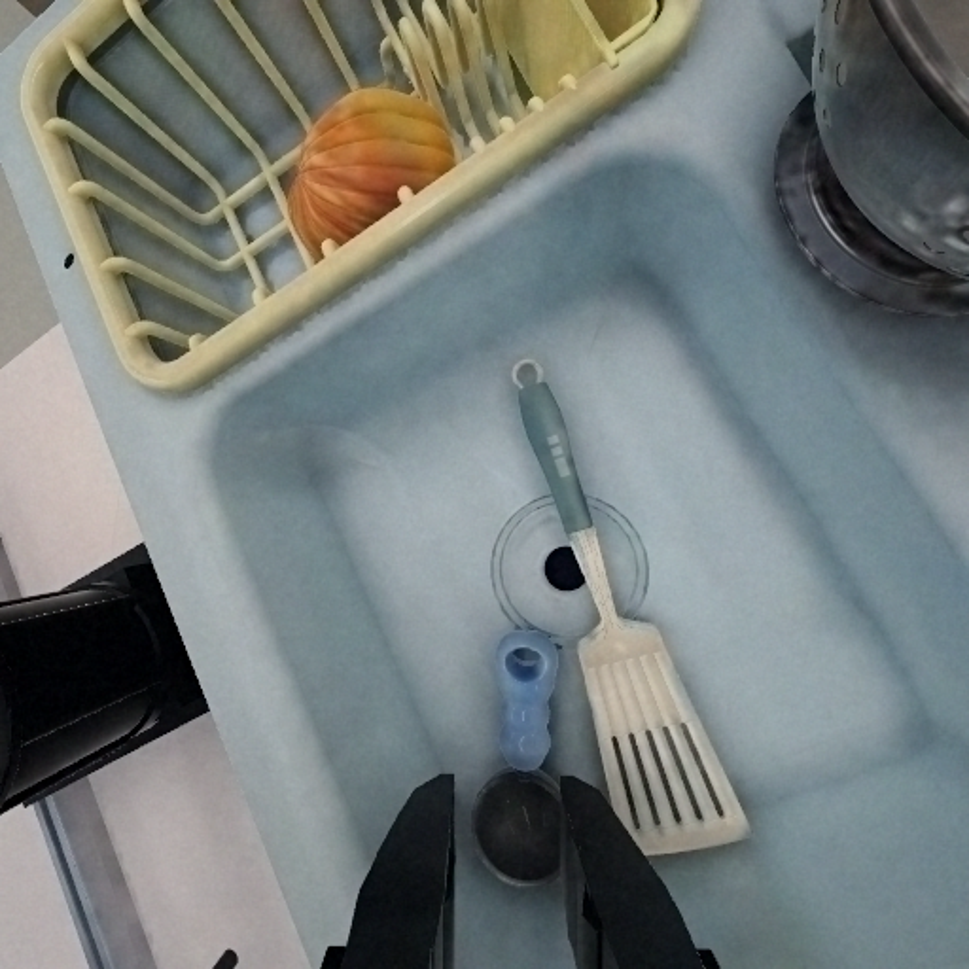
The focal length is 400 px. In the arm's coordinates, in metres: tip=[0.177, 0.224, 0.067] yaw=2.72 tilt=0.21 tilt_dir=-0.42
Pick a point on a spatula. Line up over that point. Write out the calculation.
Spatula: at (617, 665)
Where the gripper would land: (524, 732)
Error right in the picture ≈ 0.034 m
Error up in the picture ≈ 0.019 m
Picture right, in the arm's axes = (cos(yaw), sin(yaw)) = (cos(2.72), sin(2.72)) = (-0.912, 0.409)
Picture up, in the arm's axes = (-sin(yaw), cos(yaw)) = (-0.409, -0.912)
Move = error right × picture right + error up × picture up = 0.034 × (-0.912, 0.409) + 0.019 × (-0.409, -0.912) = (-0.039, -0.003) m
Goal = tip + move = (0.177, 0.224) + (-0.039, -0.003) = (0.138, 0.221) m
Distance to move = √((-0.039)² + (-0.003)²) = 0.039 m
Lined up before moving (within 0.02 m)? 0.039 ≥ 0.02, so no
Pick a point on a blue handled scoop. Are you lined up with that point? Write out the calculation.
Blue handled scoop: at (511, 839)
Where the gripper would land: (524, 732)
Error right in the picture ≈ -0.005 m
Error up in the picture ≈ -0.049 m
Picture right, in the arm's axes = (cos(yaw), sin(yaw)) = (cos(2.72), sin(2.72)) = (-0.912, 0.409)
Picture up, in the arm's axes = (-sin(yaw), cos(yaw)) = (-0.409, -0.912)
Move = error right × picture right + error up × picture up = -0.005 × (-0.912, 0.409) + (-0.049) × (-0.409, -0.912) = (0.025, 0.043) m
Goal = tip + move = (0.177, 0.224) + (0.025, 0.043) = (0.202, 0.267) m
Distance to move = √(0.025² + 0.043²) = 0.050 m
Lined up (within 0.02 m)? 0.050 ≥ 0.02, so no
